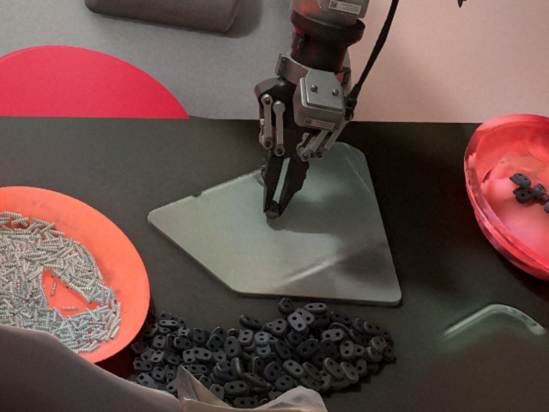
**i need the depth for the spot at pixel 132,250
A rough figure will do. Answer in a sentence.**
Measured from the camera, the spot at pixel 132,250 is 1.8 m away.

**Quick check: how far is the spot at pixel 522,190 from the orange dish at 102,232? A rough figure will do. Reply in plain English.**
Straight-line distance, the spot at pixel 522,190 to the orange dish at 102,232: 0.5 m.

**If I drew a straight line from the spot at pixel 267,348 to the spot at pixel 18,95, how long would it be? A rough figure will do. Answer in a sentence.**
The segment joining the spot at pixel 267,348 and the spot at pixel 18,95 has a length of 0.6 m.

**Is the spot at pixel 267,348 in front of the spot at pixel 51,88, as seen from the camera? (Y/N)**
Y

